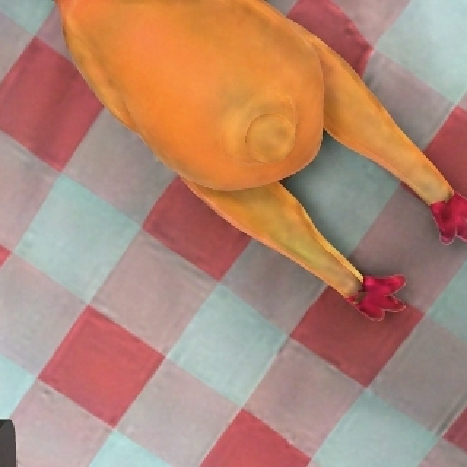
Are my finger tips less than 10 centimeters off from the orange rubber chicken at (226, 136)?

No.

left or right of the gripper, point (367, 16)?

Right.

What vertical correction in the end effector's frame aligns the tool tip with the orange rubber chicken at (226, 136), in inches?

2.1 inches up.

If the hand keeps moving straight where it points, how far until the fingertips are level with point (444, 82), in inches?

8.0 inches.

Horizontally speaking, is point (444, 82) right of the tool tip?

Yes.

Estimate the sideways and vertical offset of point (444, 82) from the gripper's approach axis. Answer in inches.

3.1 inches right, then 2.9 inches up.

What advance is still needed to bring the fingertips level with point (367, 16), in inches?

8.0 inches.

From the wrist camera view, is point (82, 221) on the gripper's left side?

Yes.

